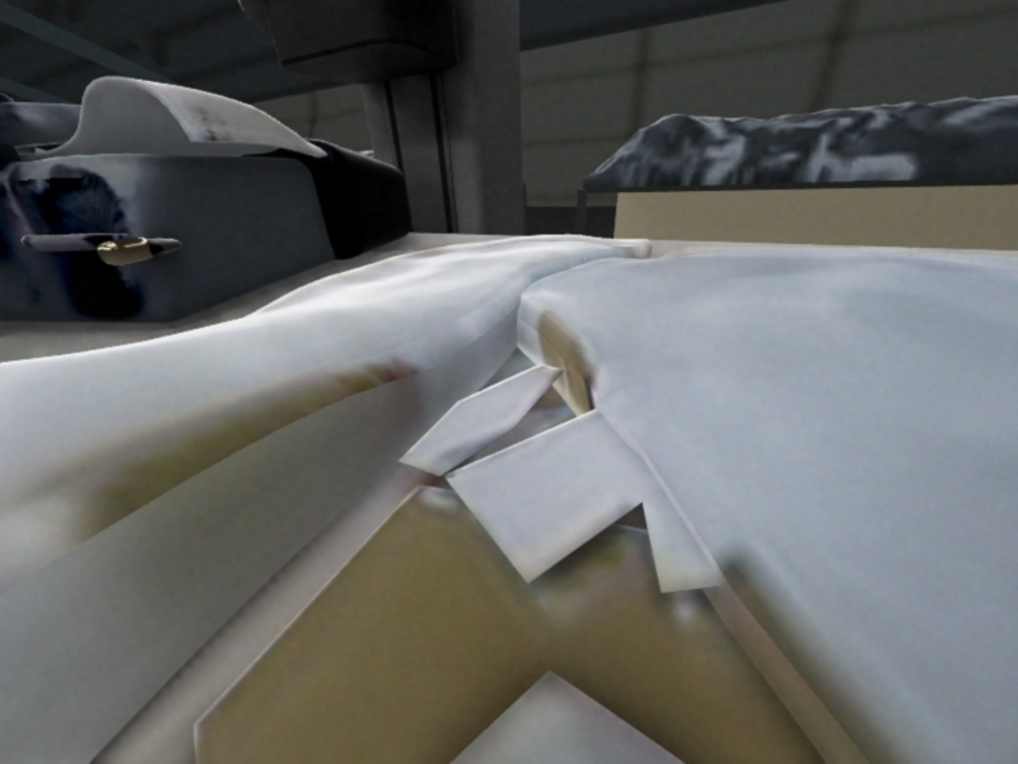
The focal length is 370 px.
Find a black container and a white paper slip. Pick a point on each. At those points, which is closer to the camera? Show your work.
Black container: pixel (163, 179), depth: about 15.6 cm
White paper slip: pixel (439, 443), depth: about 7.0 cm
Comparison: 7.0 < 15.6
Closer: white paper slip
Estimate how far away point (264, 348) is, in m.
0.068
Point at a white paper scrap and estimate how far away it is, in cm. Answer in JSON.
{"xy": [558, 499], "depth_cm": 5.9}
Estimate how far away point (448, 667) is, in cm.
4.3
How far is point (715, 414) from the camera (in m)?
0.063
